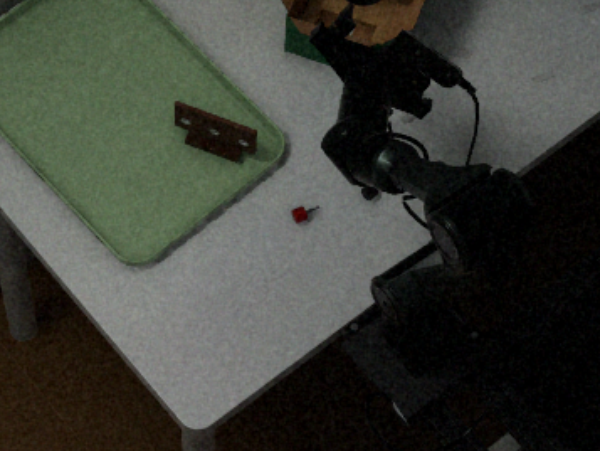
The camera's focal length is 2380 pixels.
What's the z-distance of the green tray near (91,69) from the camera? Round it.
About 297 cm.
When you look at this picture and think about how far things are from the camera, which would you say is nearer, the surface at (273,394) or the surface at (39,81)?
The surface at (39,81).
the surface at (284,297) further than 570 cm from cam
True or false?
False.
